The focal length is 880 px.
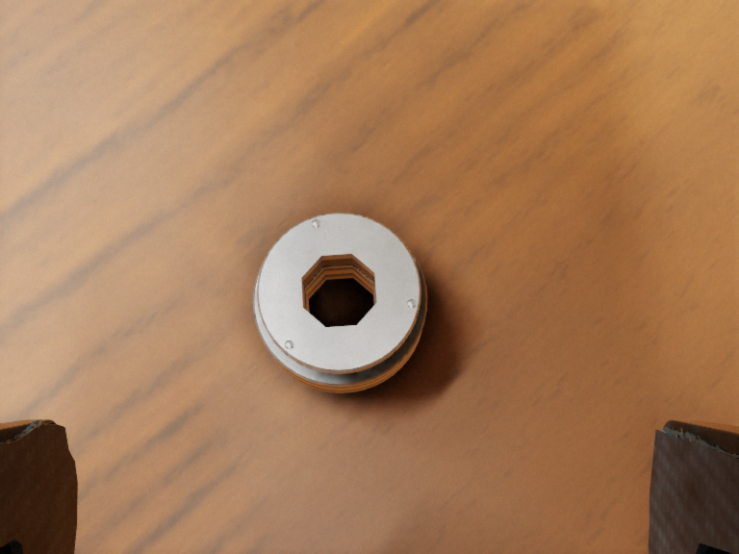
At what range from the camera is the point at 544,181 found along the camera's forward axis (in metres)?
0.15

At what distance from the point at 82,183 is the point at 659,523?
109 millimetres

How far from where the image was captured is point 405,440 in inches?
5.53

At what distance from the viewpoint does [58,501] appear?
8.5 centimetres

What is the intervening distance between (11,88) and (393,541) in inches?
4.01

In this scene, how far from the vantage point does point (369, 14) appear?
160 millimetres

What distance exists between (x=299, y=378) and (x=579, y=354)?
46 millimetres

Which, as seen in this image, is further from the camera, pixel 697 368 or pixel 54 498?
pixel 697 368

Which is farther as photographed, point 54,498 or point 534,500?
point 534,500

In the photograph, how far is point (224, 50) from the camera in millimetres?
158

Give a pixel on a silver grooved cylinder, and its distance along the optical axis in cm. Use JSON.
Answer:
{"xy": [392, 262], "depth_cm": 13.2}

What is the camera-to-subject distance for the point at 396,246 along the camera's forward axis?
0.13 m

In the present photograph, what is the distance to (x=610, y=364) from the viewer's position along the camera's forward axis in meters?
0.14

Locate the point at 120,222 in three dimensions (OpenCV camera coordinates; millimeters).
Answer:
(-42, -9, 150)

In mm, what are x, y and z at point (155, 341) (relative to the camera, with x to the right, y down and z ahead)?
(-35, 11, 145)

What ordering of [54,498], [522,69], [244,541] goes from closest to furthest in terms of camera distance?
[54,498], [244,541], [522,69]

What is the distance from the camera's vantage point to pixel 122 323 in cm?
14.5

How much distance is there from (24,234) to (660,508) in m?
0.11
